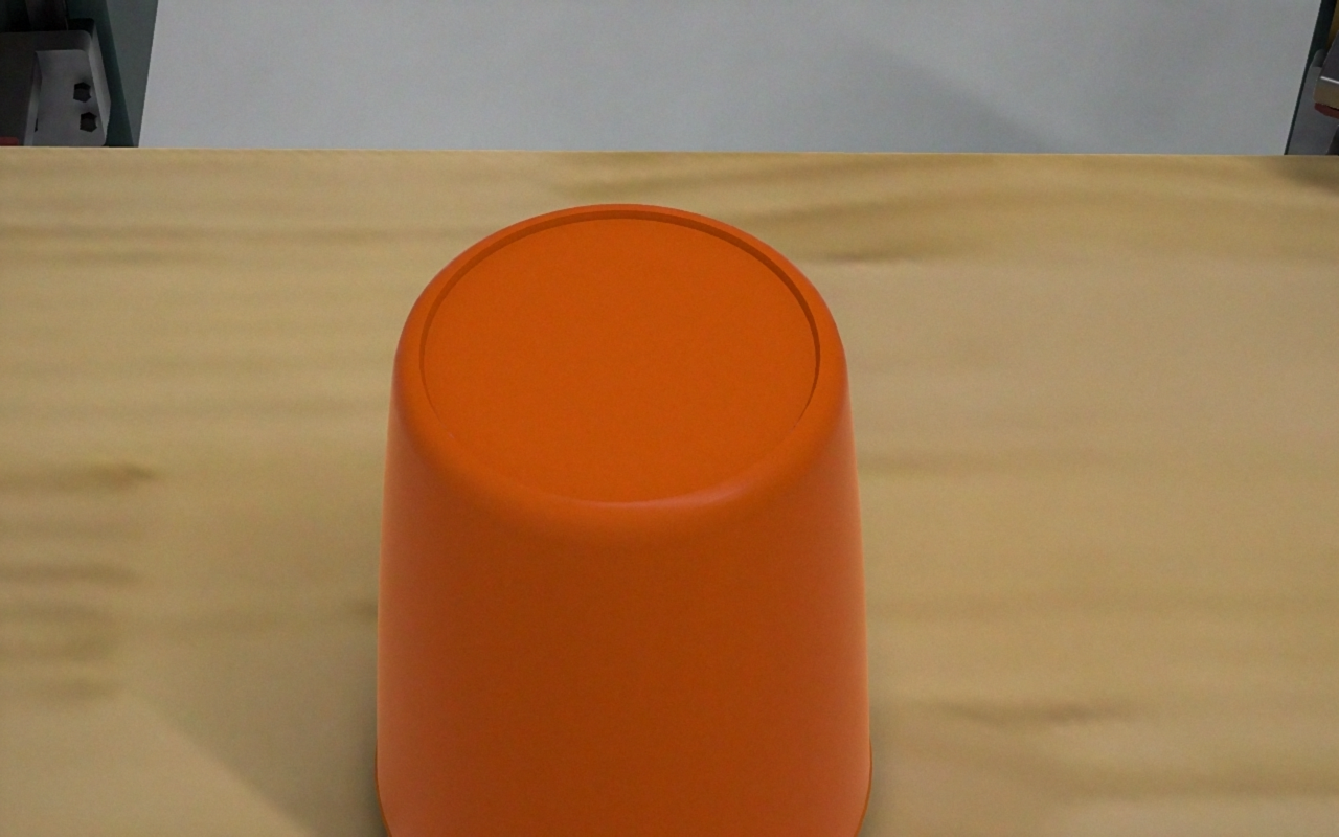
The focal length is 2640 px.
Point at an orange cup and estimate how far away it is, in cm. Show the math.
Pixel: (529, 592)
Endpoints: (380, 520), (860, 520)
Span in the image = 860 - 380 = 480 px
True span: about 5.8 cm
Depth = focal length * true span / span in the image = 2640 * 5.8 / 480 = 31.9 cm
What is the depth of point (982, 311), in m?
0.44
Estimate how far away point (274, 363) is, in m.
0.43
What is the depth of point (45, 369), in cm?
42.7
